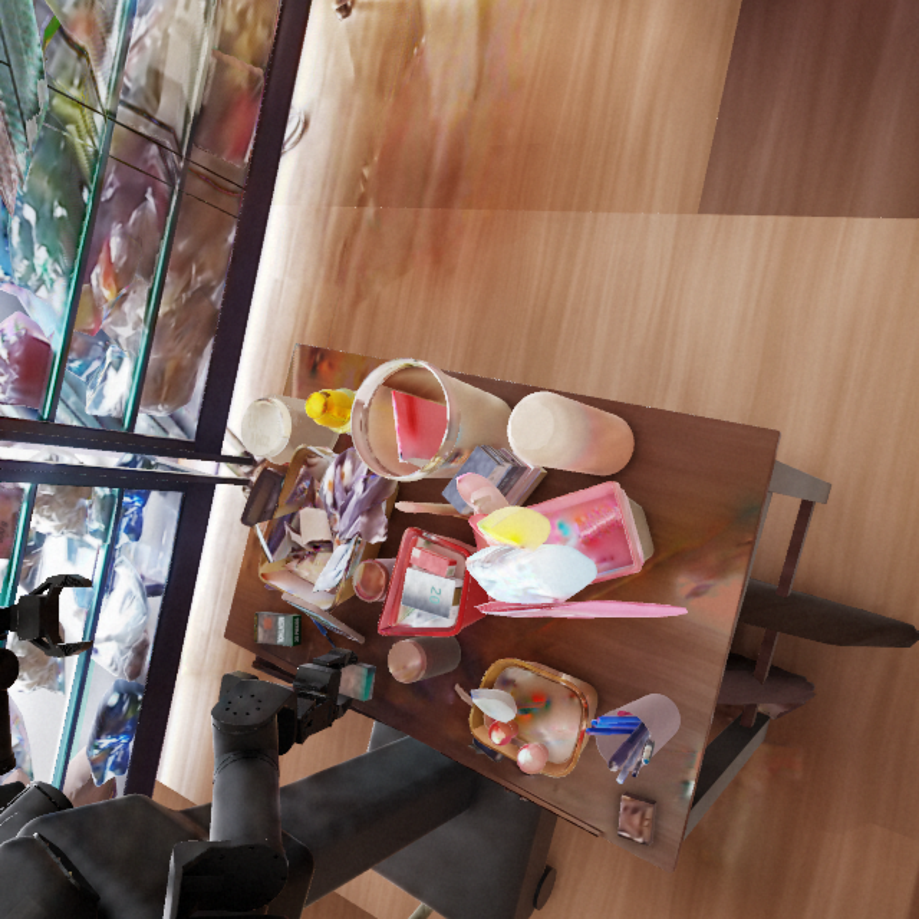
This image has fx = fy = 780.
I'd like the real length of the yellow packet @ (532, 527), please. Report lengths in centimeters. The maximum extent of the yellow packet @ (532, 527) is roughly 8.0cm.
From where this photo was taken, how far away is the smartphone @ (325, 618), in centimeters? The estimated depth of the smartphone @ (325, 618) from the camera is 124.1cm.
